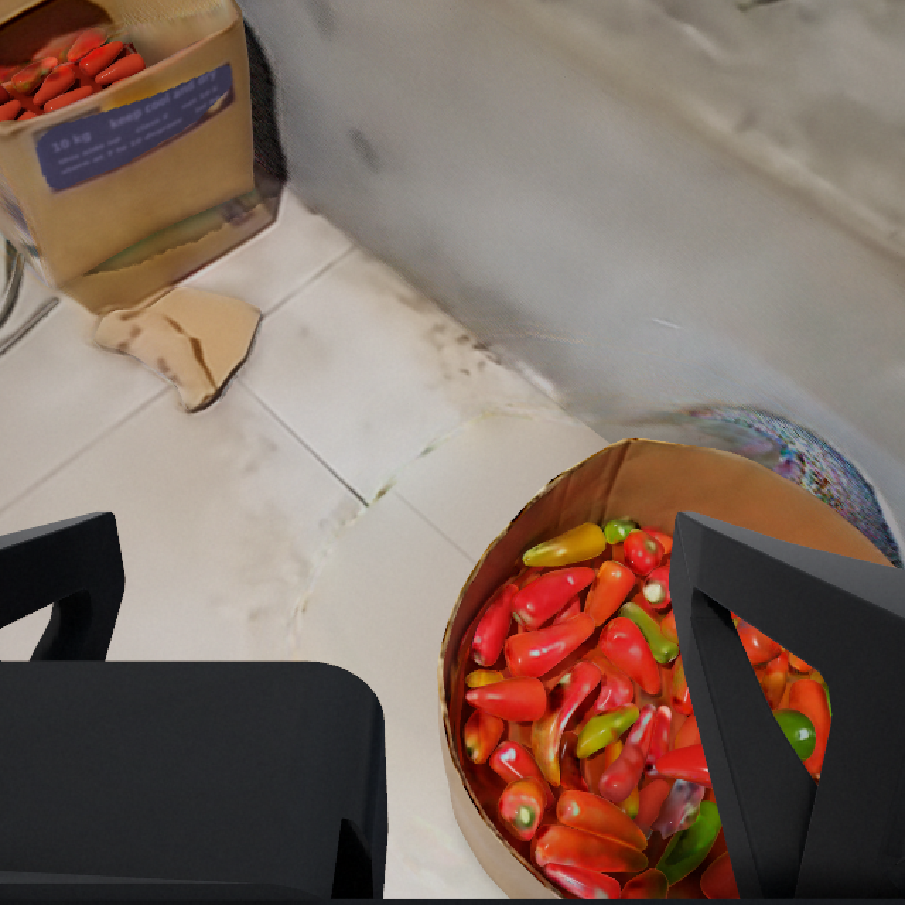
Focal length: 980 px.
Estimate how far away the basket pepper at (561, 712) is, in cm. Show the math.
True span ≈ 9.3 cm
Edges: (540, 768), (581, 662)
Span in pixels = √((581 - 540)² + (768 - 662)²) = 114 px
Distance = focal length × true span / span in pixels = 980 × 9.3 / 114 = 79.9 cm
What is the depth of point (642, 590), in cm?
88.6
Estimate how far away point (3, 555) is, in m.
0.120
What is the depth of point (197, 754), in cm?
7.0
